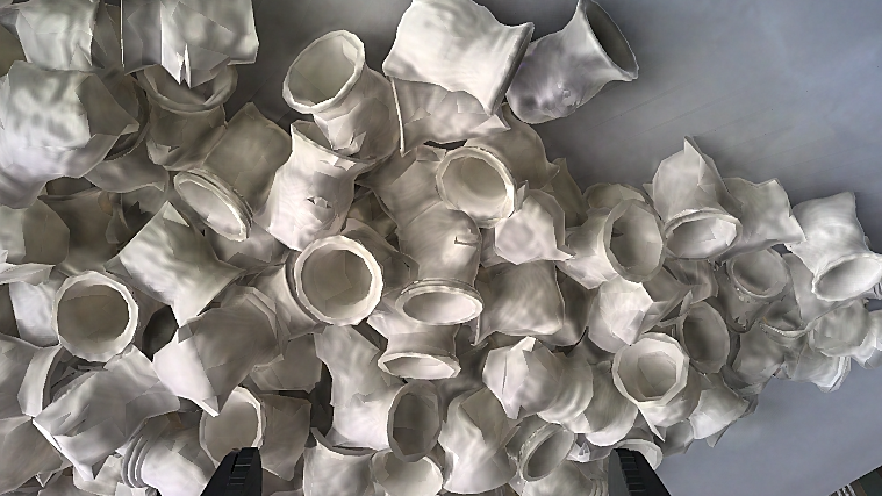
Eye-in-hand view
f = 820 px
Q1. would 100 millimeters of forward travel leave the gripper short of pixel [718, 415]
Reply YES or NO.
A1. YES

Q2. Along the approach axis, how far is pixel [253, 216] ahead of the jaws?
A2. Approximately 125 millimeters

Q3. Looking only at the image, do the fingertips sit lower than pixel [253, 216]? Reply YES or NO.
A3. YES

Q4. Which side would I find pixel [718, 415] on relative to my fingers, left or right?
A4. Right

